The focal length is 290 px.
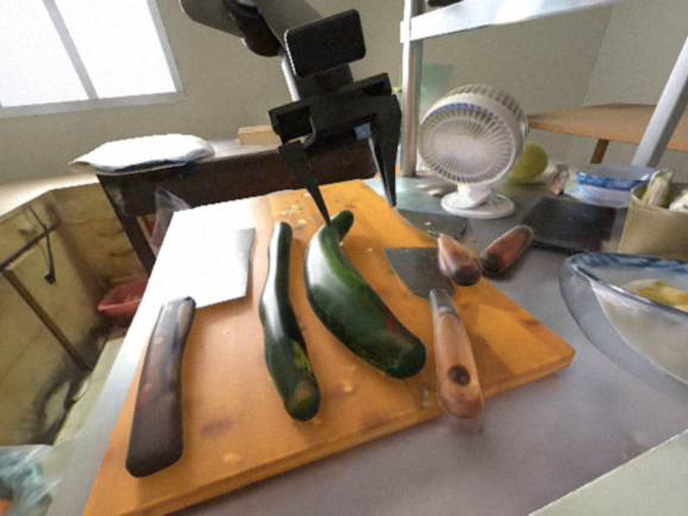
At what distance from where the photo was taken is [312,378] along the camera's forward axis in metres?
0.200

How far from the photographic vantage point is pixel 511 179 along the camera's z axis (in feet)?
1.930

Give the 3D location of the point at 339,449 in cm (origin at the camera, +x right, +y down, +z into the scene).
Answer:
(-0.3, 12.6, 19.1)

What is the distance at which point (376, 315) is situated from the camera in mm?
219

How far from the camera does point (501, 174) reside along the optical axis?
432 millimetres

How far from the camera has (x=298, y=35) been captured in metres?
0.154

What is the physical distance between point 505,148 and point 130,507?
50.7cm

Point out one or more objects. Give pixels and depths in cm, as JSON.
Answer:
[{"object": "tan container", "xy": [644, 221], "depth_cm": 28.4}, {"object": "flat black slab", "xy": [540, 225], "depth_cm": 42.1}, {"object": "silver cleaver", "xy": [192, 289], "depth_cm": 31.2}, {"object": "white desk fan", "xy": [479, 136], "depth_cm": 40.9}, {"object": "white sack", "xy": [180, 151], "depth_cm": 107.7}, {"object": "green cucumber", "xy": [302, 382], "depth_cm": 19.3}]

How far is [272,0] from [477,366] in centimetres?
31.5

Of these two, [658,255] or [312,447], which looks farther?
[658,255]

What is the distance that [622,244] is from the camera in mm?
309

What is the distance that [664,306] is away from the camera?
0.155 m

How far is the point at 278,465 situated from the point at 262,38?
32.6 centimetres

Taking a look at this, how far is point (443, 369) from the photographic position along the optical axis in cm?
20.0

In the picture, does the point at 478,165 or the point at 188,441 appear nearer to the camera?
the point at 188,441

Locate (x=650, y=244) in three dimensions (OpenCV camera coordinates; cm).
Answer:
(29.7, -1.3, 28.3)

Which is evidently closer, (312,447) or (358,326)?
(312,447)

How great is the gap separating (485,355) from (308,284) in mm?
160
